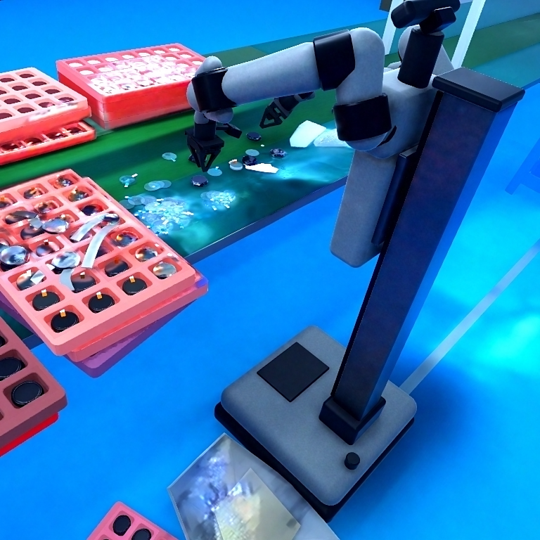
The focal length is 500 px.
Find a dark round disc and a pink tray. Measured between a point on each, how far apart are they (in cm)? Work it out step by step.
Dark round disc: at (79, 280), depth ~ 97.6 cm
Pink tray: at (110, 518), depth ~ 138.2 cm
Gap in the image plane ~ 66.9 cm
Depth gap = 138.2 - 97.6 = 40.6 cm
Distance = sqrt(gap in the image plane**2 + depth gap**2) = sqrt(66.9**2 + 40.6**2) = 78.3 cm
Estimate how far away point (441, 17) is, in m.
0.85
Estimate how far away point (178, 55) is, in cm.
187.4
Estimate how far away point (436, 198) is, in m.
0.97
